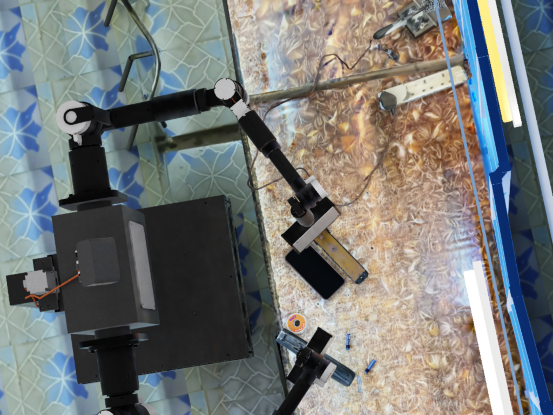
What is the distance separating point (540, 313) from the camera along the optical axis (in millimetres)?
5468

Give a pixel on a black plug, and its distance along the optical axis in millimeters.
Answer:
(387, 101), 4499 millimeters

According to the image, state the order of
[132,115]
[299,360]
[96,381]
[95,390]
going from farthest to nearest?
[95,390] → [96,381] → [132,115] → [299,360]

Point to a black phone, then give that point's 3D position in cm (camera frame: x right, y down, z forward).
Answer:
[309,268], at (8.8, 16.1, 452.4)

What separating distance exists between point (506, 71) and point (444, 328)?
777 millimetres

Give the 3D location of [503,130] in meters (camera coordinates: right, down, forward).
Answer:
(0.736, -0.249, 5.543)

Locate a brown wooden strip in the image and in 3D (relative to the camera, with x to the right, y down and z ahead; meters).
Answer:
(409, 71), at (0.352, -0.360, 4.531)

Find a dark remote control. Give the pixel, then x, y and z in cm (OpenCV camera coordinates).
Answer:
(290, 339), at (3.7, 34.3, 446.1)

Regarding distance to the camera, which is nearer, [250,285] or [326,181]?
[326,181]

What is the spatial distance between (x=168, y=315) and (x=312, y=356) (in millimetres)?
1192

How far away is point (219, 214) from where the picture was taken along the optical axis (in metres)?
5.251

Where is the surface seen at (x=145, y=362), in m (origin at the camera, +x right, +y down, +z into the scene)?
(-0.401, 0.474, 5.240)

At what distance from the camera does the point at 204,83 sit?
223.87 inches

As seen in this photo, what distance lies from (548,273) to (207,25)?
4.563 feet

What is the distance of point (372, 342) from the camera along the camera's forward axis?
14.763ft

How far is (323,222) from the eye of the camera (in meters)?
4.366

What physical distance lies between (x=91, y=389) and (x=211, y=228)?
77.4 centimetres

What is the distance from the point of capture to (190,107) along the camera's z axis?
4.359m

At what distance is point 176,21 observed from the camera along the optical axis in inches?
225.21

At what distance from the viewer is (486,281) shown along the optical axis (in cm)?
447.8

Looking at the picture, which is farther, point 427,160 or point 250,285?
point 250,285
